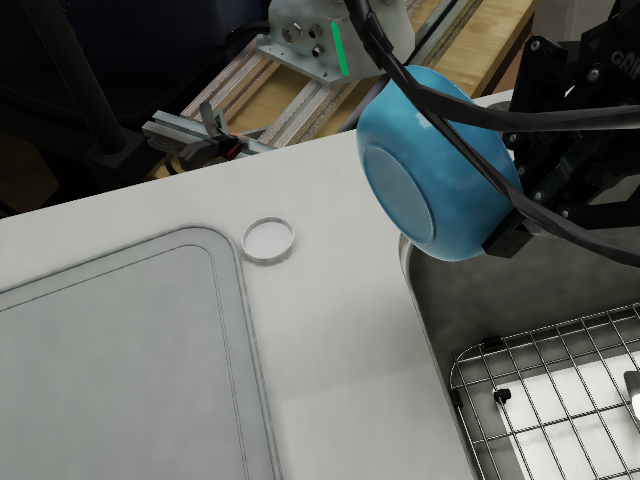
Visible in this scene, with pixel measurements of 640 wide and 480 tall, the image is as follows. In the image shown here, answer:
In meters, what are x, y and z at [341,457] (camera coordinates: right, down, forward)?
(0.014, 0.137, 0.439)

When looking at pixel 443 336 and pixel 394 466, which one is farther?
pixel 443 336

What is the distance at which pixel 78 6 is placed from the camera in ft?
3.087

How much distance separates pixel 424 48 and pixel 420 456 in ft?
2.141

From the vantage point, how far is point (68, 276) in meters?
0.562

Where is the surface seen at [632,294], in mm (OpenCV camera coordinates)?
(325, 57, 723)

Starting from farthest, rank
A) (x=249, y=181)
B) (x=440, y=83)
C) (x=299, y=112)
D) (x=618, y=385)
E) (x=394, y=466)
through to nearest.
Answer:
1. (x=299, y=112)
2. (x=618, y=385)
3. (x=249, y=181)
4. (x=394, y=466)
5. (x=440, y=83)

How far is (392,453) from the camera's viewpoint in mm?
436

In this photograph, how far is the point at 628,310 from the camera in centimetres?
72.2

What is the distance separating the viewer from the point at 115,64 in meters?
1.020

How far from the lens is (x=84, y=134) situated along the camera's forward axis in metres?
0.977

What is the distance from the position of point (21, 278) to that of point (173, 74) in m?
0.519

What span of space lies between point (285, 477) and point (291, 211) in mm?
219

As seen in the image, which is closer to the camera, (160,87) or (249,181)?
(249,181)

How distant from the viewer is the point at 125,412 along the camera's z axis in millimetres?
479

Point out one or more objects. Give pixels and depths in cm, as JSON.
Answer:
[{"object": "lid", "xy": [261, 242], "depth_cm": 55.4}, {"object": "sink grid", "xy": [495, 342], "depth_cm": 70.9}]

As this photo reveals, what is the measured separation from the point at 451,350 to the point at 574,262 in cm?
15.0

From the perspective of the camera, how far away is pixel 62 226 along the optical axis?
0.602m
